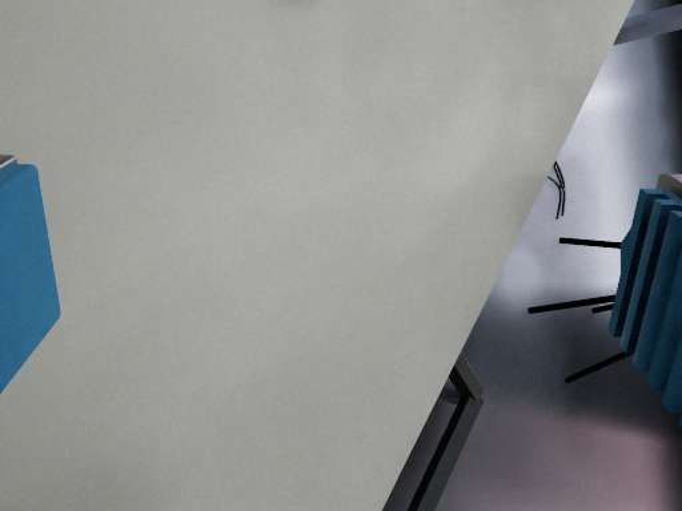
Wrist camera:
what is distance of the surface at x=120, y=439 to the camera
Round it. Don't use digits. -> Eight inches
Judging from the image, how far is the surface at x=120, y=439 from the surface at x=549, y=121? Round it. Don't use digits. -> Twelve inches
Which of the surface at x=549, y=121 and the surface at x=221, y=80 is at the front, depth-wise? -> The surface at x=221, y=80
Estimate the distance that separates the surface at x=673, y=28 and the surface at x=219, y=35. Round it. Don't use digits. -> Sixty-three inches
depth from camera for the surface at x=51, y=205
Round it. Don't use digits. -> Seven inches
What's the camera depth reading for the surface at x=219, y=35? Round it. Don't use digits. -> Nine inches
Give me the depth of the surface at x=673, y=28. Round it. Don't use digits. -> Sixty inches
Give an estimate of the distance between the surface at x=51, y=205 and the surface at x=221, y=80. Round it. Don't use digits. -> Three inches
